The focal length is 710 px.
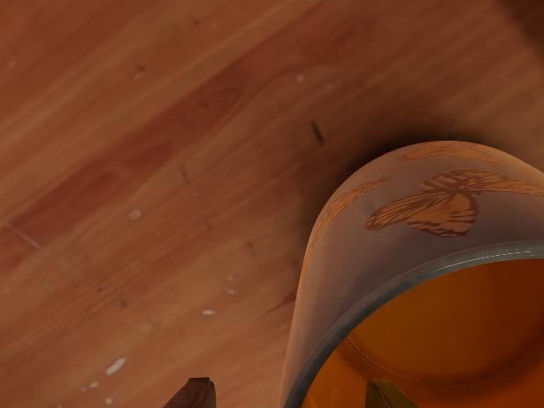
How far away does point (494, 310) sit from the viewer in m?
0.218

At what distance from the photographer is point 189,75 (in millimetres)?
218

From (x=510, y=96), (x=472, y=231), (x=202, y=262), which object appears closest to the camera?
(x=472, y=231)

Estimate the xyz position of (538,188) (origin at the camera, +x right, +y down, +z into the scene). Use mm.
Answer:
(54, -3, 142)

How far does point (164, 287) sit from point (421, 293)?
0.273ft

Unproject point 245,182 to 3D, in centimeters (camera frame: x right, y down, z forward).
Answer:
(-0.8, -0.7, 22.4)

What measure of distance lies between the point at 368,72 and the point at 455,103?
2.8cm

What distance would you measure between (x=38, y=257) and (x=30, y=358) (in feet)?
0.120

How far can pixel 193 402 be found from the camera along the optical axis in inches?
4.93

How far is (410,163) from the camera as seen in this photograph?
179 millimetres

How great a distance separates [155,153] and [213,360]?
0.237ft

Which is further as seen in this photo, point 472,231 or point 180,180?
point 180,180

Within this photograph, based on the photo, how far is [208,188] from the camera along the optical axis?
0.226 meters

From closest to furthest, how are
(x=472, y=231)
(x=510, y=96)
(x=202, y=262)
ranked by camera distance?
(x=472, y=231)
(x=510, y=96)
(x=202, y=262)

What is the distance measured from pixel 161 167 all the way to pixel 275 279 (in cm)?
5.2

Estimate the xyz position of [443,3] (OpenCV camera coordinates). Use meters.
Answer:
(0.051, -0.059, 0.207)

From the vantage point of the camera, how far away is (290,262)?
0.229 m

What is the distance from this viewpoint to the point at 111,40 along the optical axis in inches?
8.58

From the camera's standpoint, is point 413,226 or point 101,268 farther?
point 101,268

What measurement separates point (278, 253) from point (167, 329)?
1.82 inches

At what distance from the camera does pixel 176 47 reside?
8.53 inches

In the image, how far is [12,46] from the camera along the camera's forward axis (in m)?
0.221
